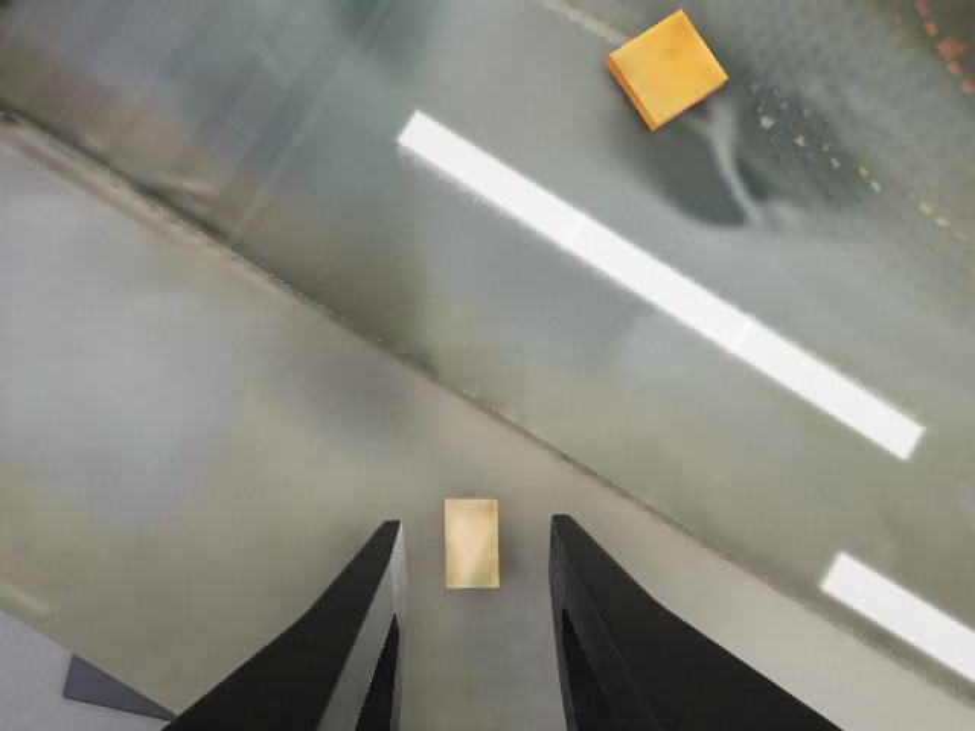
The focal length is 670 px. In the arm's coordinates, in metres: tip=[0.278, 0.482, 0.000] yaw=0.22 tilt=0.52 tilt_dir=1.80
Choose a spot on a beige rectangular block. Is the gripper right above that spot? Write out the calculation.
Beige rectangular block: at (473, 533)
Spot straight below the gripper: (476, 530)
Offset right in the picture ~ -0.001 m
Offset up in the picture ~ 0.000 m
Picture right, in the arm's axes = (cos(yaw), sin(yaw)) = (cos(0.22), sin(0.22)) = (0.976, 0.218)
Picture up, in the arm's axes = (-sin(yaw), cos(yaw)) = (-0.218, 0.976)
Move = offset right * picture right + offset up * picture up = -0.001 * (0.976, 0.218) + 0.000 * (-0.218, 0.976) = (-0.001, 0.000) m
Target = tip + move = (0.278, 0.482) + (-0.001, 0.000) = (0.277, 0.482) m
Distance to move = sqrt((-0.001)**2 + 0.000**2) = 0.001 m
Lined up (within 0.02 m)? 0.001 < 0.02, so yes
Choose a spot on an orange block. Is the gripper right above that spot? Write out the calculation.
Orange block: at (687, 69)
Spot straight below the gripper: (476, 530)
Offset right in the picture ~ 0.042 m
Offset up in the picture ~ 0.087 m
Picture right, in the arm's axes = (cos(yaw), sin(yaw)) = (cos(0.22), sin(0.22)) = (0.976, 0.218)
Picture up, in the arm's axes = (-sin(yaw), cos(yaw)) = (-0.218, 0.976)
Move = offset right * picture right + offset up * picture up = 0.042 * (0.976, 0.218) + 0.087 * (-0.218, 0.976) = (0.022, 0.094) m
Target = tip + move = (0.278, 0.482) + (0.022, 0.094) = (0.300, 0.576) m
Distance to move = sqrt(0.022**2 + 0.094**2) = 0.097 m
Lined up (within 0.02 m)? 0.097 >= 0.02, so no
